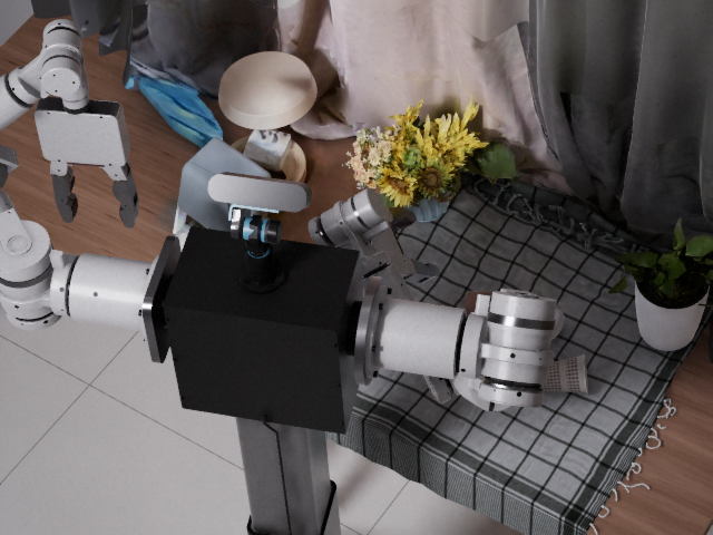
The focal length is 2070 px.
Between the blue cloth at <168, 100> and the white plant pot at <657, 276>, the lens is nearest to the white plant pot.
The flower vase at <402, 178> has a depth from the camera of 4.05 m.
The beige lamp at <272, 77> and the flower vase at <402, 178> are 0.35 m apart.
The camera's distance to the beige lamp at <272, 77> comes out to 4.17 m.
